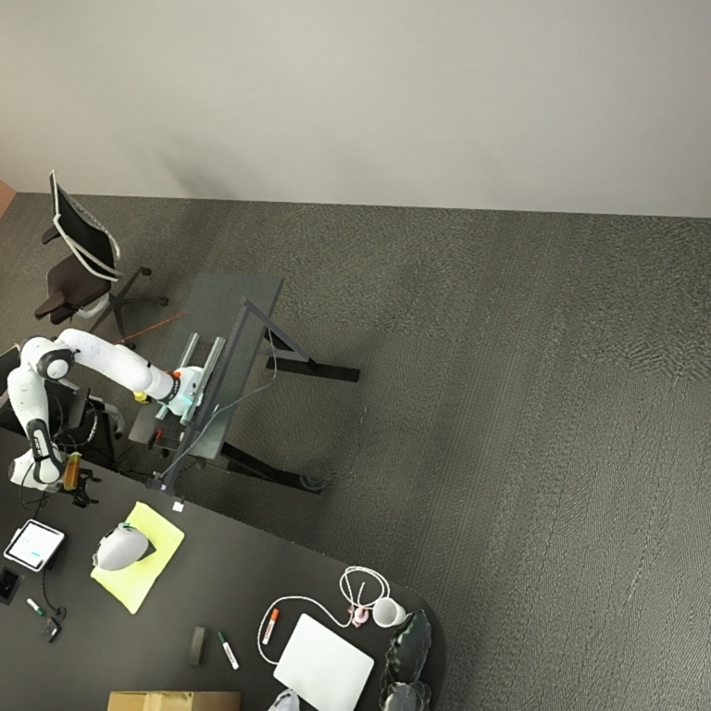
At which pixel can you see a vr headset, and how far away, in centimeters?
[111,552], 235.7 centimeters

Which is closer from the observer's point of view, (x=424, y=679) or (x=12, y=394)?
(x=424, y=679)

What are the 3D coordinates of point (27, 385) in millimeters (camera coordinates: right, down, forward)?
(-1088, 100, 2043)

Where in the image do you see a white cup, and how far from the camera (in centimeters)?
(395, 614), 201.8 centimeters

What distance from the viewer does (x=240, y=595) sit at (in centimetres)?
228.7

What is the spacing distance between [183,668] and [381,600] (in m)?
0.853

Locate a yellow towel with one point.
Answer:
(134,589)

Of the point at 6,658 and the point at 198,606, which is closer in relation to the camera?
the point at 198,606

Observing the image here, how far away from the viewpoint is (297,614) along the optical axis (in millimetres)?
2164

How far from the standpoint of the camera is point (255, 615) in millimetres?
2229

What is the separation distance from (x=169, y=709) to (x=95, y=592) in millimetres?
822

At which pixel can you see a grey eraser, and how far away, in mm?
(201, 641), 2240 mm

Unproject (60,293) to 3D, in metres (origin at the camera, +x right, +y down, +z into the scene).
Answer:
(-1.781, -0.377, 3.721)

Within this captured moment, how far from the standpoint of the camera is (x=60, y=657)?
2.499 meters

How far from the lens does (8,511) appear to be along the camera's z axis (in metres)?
2.991

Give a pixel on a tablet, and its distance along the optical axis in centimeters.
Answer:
(27,550), 272.8 centimeters

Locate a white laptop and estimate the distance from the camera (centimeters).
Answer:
(346, 667), 200.0 centimeters

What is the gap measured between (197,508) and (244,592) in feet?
1.396

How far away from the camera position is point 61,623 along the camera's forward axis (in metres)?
2.571

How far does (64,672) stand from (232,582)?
823 mm

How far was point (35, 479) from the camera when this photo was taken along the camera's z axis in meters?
2.144

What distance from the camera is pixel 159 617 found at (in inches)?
94.08
